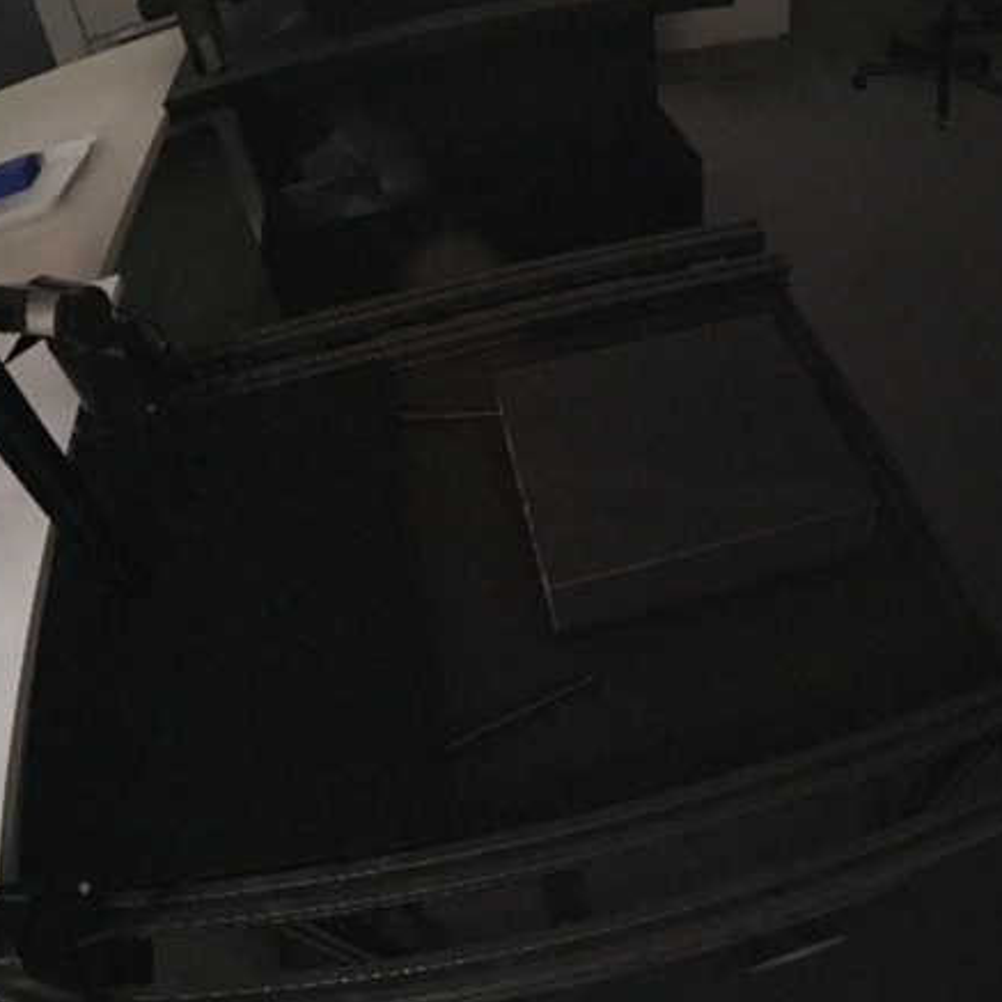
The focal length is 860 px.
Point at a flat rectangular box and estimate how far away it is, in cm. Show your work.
Position in the image: (748, 443)
Edges: (525, 505), (836, 425)
Apparent span = √((836 - 525)² + (505 - 425)²) = 321 px
Physical span ≈ 25.9 cm
Distance = focal length × physical span / apparent span = 860 × 25.9 / 321 = 69.4 cm
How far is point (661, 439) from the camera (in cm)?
68.4
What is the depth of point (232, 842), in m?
0.535
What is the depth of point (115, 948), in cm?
51.4
